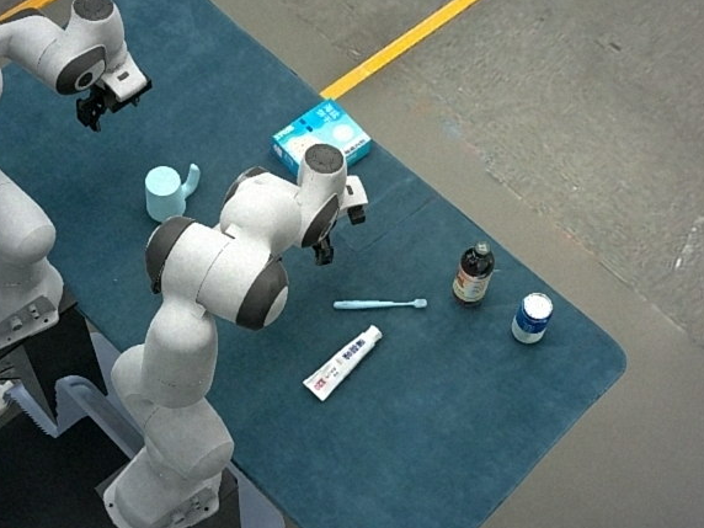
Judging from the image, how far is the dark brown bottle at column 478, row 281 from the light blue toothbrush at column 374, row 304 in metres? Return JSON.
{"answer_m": 0.22}
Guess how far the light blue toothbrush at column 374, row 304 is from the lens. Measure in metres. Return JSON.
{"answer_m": 2.53}
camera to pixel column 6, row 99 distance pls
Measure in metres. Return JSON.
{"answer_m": 2.72}
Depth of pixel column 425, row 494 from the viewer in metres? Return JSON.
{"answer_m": 2.37}
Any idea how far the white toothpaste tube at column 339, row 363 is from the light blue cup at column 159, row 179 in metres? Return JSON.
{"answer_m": 0.52}
